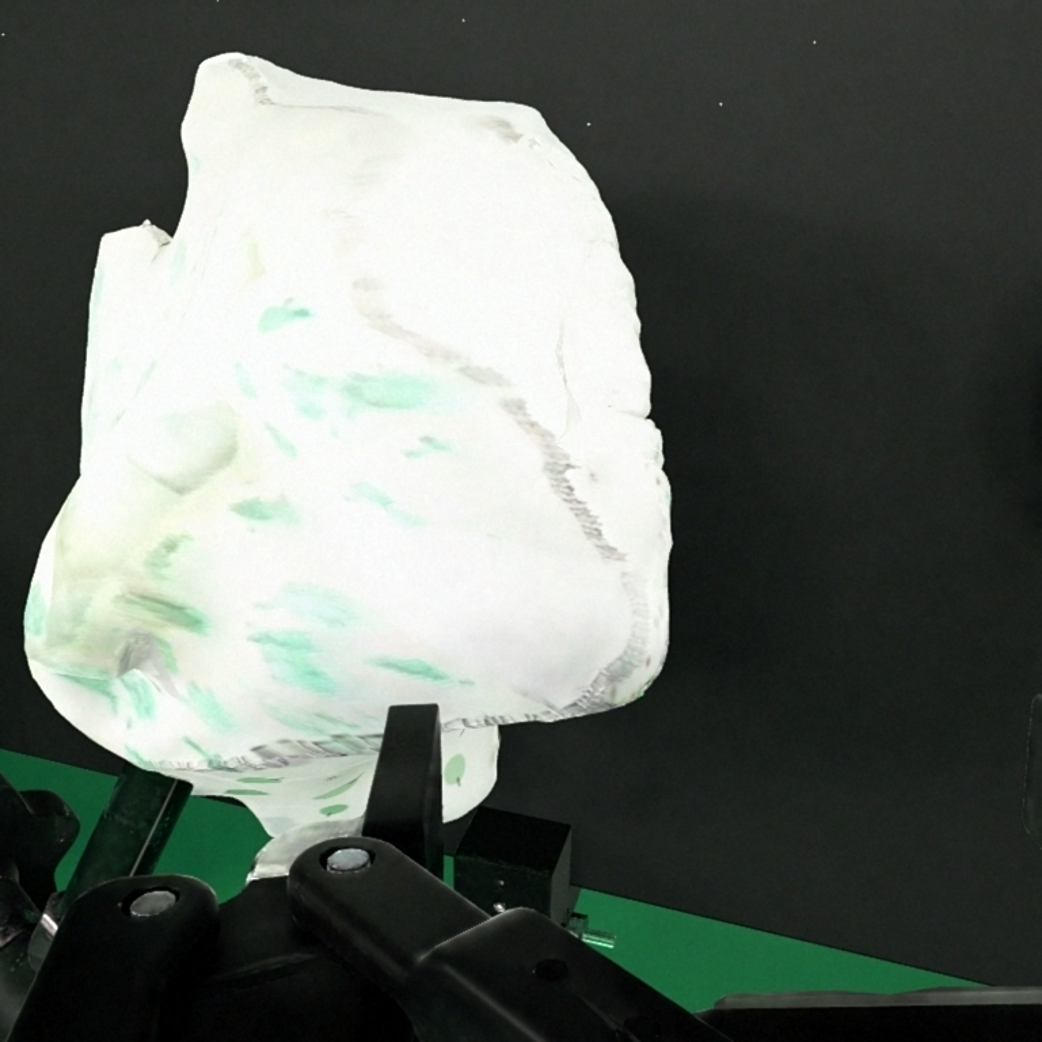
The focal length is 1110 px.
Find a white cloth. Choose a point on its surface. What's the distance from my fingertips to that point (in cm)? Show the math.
Where the fingertips would meet: at (719, 722), depth ~ 17.1 cm
White cloth: at (339, 419), depth ~ 22.3 cm
Ahead = object depth - fingertip depth = 22.3 - 17.1 = 5.2 cm
Right of the fingertips ~ -6.7 cm
Down from the fingertips ~ -5.1 cm
Straight-line distance = sqrt(ahead**2 + right**2 + down**2) = sqrt(5.2**2 + (-6.7)**2 + (-5.1)**2) = 9.9 cm
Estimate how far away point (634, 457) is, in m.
0.245
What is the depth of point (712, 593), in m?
0.441
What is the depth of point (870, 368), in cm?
39.0
